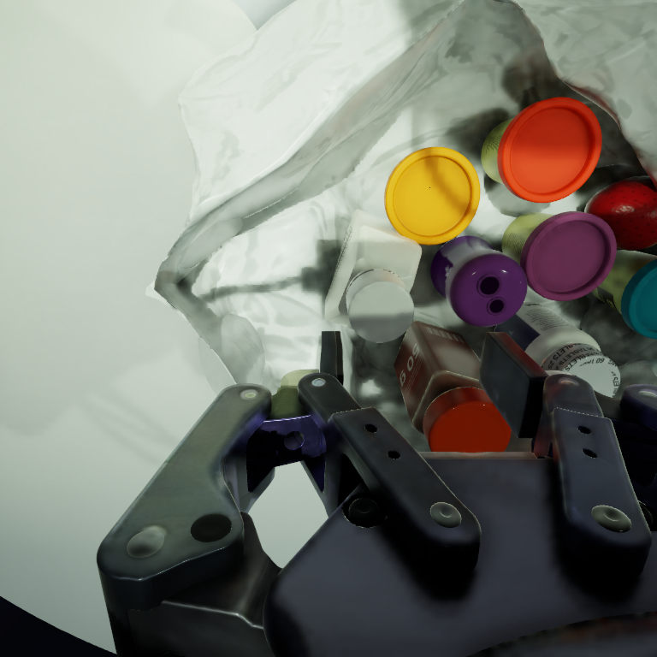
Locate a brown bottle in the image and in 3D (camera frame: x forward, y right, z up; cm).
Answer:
(451, 364), at (25.6, 7.2, -2.1)

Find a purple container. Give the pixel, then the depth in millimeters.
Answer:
(476,301), 248 millimeters

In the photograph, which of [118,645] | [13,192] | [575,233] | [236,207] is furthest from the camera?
[13,192]

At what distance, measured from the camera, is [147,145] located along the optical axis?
0.904 ft

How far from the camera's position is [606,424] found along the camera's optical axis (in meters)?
0.095

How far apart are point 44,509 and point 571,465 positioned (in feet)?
1.479

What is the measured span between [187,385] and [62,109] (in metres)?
0.202

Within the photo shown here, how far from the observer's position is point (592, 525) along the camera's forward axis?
69 mm

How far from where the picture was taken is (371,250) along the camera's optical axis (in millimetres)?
215

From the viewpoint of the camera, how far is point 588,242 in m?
0.244

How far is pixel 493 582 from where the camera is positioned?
0.067m

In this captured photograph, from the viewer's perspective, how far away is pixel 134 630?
2.74 inches

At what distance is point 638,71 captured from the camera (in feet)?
0.674

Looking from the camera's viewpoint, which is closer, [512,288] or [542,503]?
[542,503]

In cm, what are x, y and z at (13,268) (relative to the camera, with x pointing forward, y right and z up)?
(30.6, -22.2, 4.2)

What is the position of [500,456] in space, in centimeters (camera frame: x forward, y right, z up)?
(9.6, 3.8, -2.8)

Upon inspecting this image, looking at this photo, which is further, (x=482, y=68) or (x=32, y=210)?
(x=32, y=210)

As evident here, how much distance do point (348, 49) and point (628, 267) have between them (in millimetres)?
214

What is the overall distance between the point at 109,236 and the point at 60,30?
11.9cm
